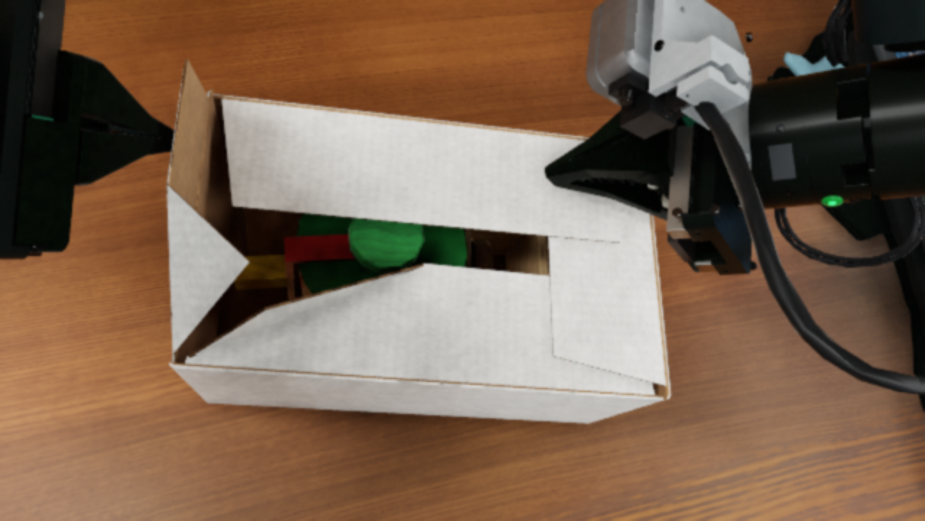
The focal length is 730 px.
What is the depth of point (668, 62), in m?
0.263
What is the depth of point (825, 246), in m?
0.562
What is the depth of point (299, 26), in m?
0.535
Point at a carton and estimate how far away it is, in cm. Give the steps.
Position in the image: (435, 171)
Edge pixels: (167, 229), (657, 256)
Size in the image = √((657 - 167)² + (256 - 229)²) = 491 px
True size ≈ 24.7 cm
Depth = focal length · true size / size in the image = 730 · 24.7 / 491 = 36.7 cm
